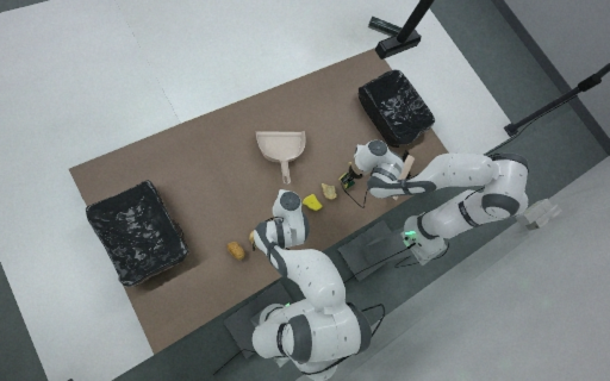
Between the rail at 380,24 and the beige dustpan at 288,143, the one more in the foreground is the beige dustpan.
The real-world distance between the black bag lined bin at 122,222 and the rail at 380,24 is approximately 1.61 m.
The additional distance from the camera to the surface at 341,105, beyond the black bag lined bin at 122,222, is 0.45 m.
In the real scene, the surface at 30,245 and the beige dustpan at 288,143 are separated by 1.07 m, point to point.
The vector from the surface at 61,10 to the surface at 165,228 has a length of 1.15 m.
